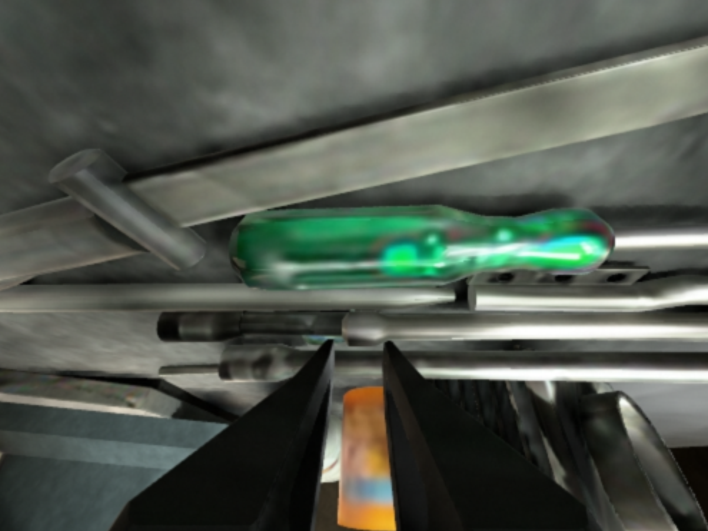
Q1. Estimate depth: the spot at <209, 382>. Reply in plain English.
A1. Maybe 8.4 inches.

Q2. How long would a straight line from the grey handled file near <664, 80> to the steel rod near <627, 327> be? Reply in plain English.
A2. The distance is about 3.0 inches.

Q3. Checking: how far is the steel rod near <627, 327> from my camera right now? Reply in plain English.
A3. 3.3 inches.

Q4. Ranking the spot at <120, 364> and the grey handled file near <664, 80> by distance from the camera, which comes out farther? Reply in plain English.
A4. The spot at <120, 364>.

